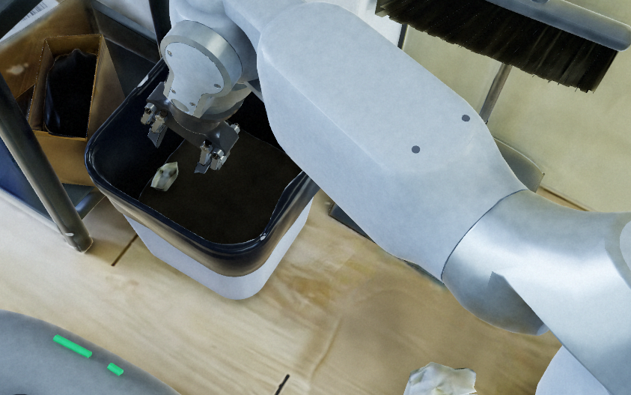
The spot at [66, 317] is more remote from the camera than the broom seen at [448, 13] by twenty-two centimetres.
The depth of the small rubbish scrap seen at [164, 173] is ninety-one centimetres.
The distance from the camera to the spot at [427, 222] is thirty-seven centimetres.
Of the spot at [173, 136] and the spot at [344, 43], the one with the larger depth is the spot at [173, 136].
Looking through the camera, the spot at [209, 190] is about ninety-three centimetres away.
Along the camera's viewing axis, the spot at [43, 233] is one hundred three centimetres out.
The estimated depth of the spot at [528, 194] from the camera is thirty-seven centimetres.
